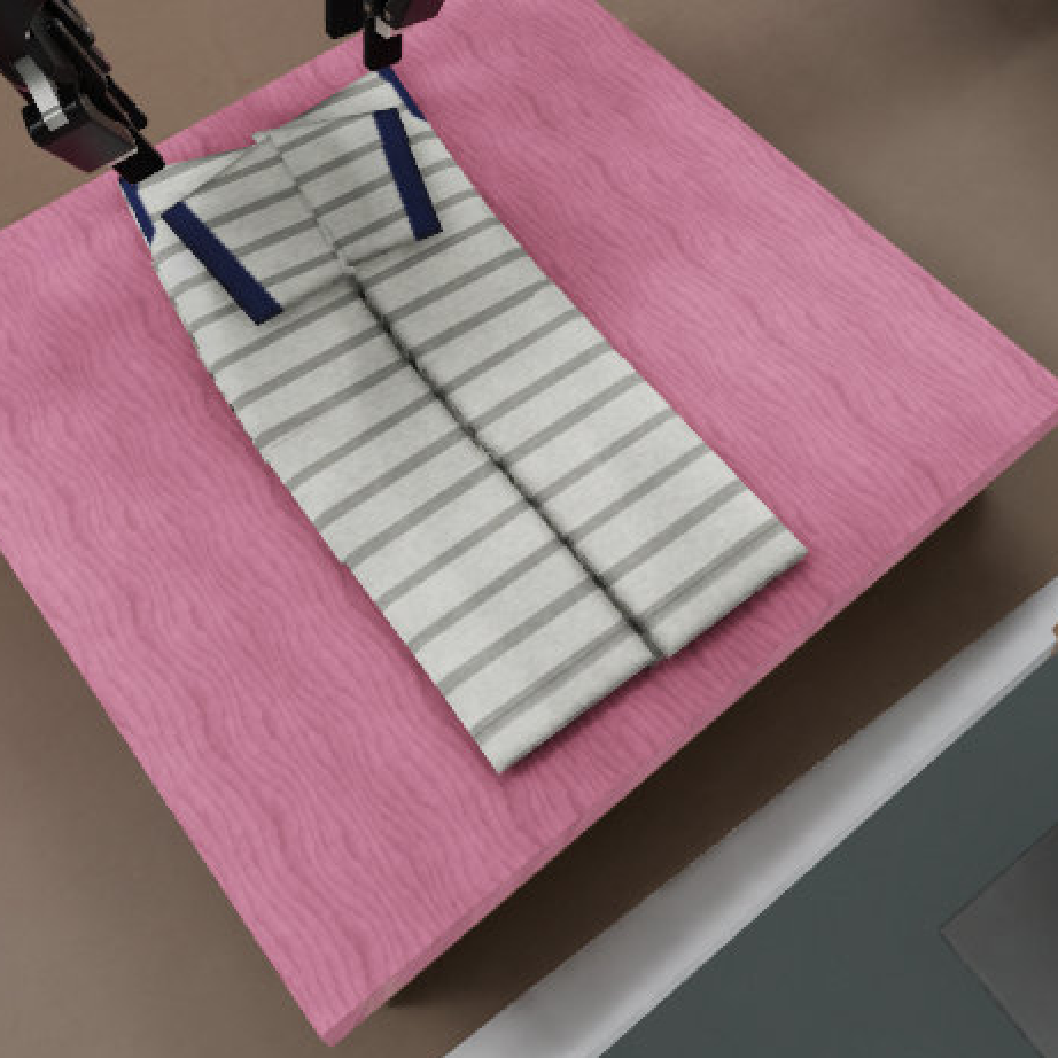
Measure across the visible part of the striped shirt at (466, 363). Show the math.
Actual span ≈ 16.6 cm
Opposite edges: (291, 494), (562, 292)
Span in pixels = √((562 - 291)² + (494 - 292)²) = 338 px
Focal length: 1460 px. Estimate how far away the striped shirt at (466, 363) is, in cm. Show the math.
Distance from the camera = focal length × actual span / span in pixels = 1460 × 16.6 / 338 = 71.7 cm
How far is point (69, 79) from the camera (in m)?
0.688
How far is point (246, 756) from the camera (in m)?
0.612
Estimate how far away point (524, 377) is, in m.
0.713
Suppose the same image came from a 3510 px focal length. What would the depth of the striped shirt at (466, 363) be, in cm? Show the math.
Distance from the camera = focal length × actual span / span in pixels = 3510 × 16.6 / 338 = 172.4 cm
